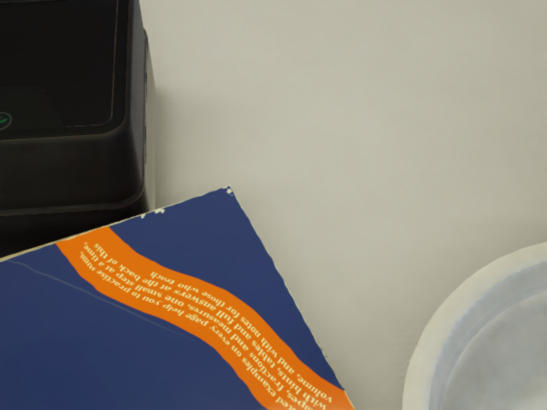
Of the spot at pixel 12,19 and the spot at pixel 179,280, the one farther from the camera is the spot at pixel 12,19.
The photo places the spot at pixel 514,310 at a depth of 0.297 m.
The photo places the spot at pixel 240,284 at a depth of 0.298 m.
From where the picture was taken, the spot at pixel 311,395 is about 0.272 m away.
